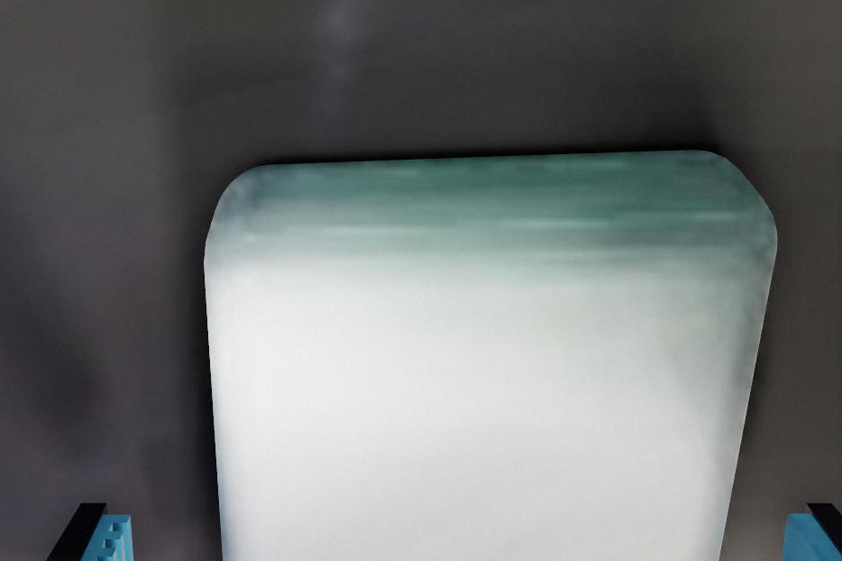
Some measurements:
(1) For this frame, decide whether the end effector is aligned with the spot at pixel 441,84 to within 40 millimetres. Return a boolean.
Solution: False
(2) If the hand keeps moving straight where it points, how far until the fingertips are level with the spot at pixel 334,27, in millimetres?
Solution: About 6 millimetres
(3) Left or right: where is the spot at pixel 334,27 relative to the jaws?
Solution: Left
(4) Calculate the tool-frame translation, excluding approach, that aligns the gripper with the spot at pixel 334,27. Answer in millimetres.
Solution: Left by 16 millimetres, up by 74 millimetres
